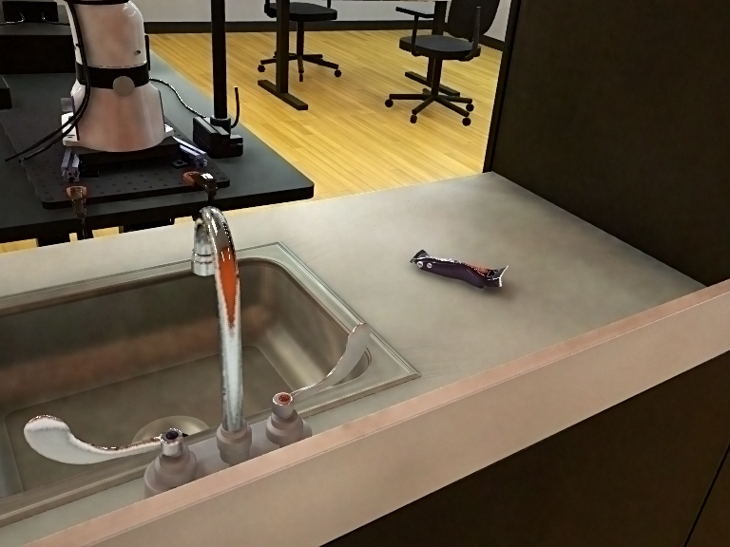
Give me the depth of the faucet spout located at [208, 225]. [cm] Format: JSON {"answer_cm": 53.1}
Tell me how far into the scene the purple snack bar located at [451, 266] sits, measured from the camera. [cm] Format: JSON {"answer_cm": 95.9}
What is the depth value of the faucet handle located at [65, 446] in cm? Format: JSON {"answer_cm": 54.0}
